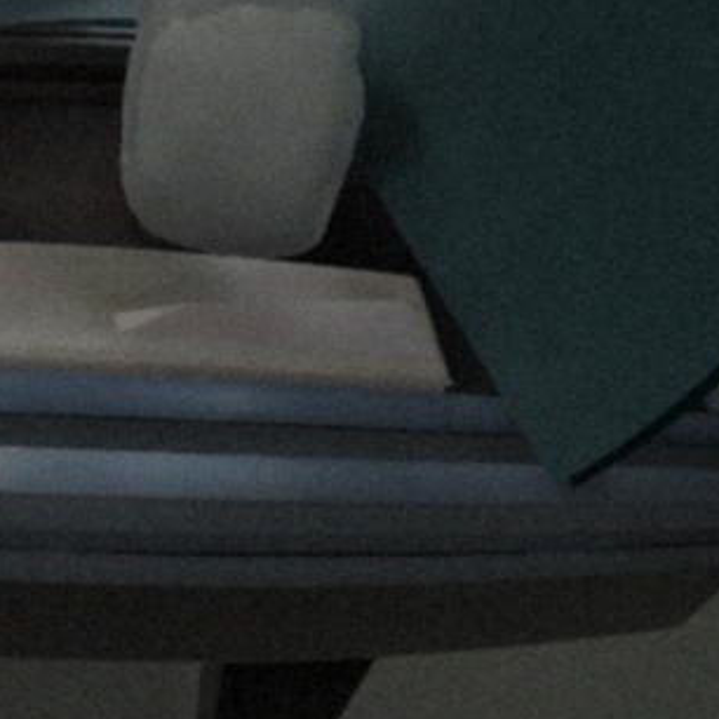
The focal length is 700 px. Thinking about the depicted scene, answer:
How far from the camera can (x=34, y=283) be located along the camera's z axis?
0.091 m

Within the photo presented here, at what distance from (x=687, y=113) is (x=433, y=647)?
0.095 meters

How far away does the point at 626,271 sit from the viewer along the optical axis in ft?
0.291

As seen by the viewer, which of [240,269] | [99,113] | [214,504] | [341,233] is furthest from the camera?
[99,113]

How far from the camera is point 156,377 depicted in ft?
0.286

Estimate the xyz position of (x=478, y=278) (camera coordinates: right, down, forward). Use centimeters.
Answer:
(1.8, -1.3, 10.8)

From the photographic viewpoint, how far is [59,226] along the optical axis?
0.142 m

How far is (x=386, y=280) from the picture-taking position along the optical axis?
0.365 feet

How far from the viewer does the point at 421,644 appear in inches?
4.46

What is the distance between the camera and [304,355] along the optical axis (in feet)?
0.309

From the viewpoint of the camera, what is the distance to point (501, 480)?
0.087 m

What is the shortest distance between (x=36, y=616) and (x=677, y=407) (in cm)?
9.2

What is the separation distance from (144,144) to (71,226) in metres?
0.031

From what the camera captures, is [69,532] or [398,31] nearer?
[69,532]

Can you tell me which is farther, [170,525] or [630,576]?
[630,576]

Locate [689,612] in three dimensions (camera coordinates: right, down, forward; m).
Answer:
(0.069, 0.051, 0.127)

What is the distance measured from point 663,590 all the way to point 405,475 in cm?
6.7

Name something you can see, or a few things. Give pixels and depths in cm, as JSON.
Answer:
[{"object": "cream rectangular block", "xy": [207, 316], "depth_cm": 8.9}]
